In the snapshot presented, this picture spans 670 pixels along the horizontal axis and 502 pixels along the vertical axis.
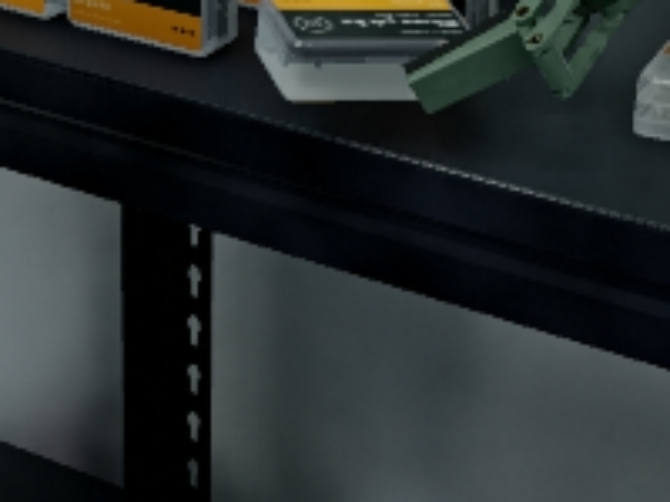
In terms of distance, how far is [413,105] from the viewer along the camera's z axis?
114.1cm

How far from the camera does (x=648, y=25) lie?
1.25 metres

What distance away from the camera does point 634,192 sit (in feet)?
3.46

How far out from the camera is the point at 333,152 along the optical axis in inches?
43.48

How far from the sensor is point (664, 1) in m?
1.28

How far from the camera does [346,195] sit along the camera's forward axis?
1.11m

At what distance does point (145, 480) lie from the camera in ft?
5.62
